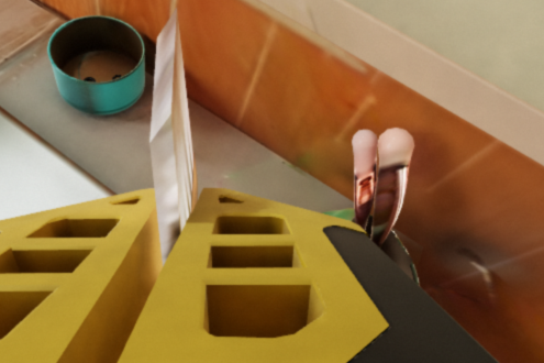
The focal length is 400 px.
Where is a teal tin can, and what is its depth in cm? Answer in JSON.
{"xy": [107, 56], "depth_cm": 39.4}
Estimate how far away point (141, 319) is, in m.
0.033
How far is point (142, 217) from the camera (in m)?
0.062
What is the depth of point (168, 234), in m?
0.062
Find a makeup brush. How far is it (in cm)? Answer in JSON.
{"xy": [362, 199], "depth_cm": 26.2}
